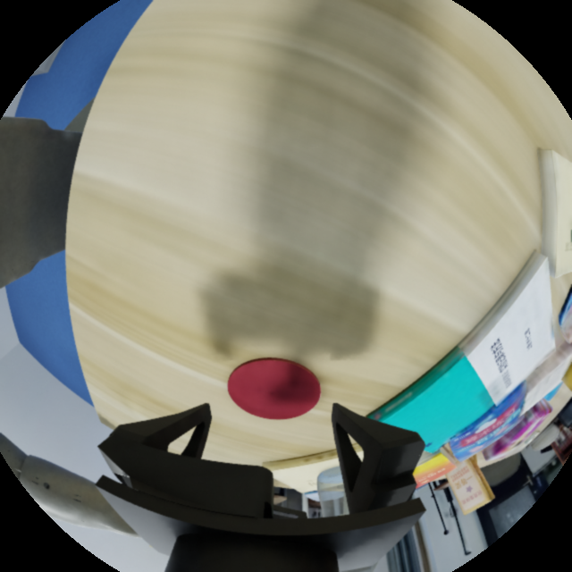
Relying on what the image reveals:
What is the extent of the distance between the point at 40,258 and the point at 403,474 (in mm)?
392

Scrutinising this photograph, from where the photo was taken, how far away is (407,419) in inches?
7.75

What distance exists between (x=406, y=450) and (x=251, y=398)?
0.556 ft

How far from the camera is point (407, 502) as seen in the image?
1.50 inches

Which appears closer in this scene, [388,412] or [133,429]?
[133,429]

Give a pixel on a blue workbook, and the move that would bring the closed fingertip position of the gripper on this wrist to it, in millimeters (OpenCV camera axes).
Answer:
(496, 427), offset (384, 165, 84)

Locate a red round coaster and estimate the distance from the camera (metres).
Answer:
(278,391), 0.198 metres

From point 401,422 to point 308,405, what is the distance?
0.11 m

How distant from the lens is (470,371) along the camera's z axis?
17.5 cm

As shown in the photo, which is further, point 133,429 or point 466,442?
point 466,442

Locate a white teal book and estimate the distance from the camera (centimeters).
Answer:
(524, 306), 14.1 centimeters

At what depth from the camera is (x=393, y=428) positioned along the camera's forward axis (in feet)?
0.25

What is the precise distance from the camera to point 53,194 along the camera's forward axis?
153 millimetres

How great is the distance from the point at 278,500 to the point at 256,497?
186.8cm

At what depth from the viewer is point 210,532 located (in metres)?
0.03

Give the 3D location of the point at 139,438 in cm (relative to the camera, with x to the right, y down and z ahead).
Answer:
(-5.9, 6.1, 6.4)

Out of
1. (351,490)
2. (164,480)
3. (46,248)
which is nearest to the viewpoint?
(164,480)

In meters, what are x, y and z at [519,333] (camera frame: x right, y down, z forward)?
(0.263, 0.054, 0.155)

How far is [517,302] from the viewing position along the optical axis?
140 mm

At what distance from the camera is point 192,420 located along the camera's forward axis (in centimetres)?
10.8
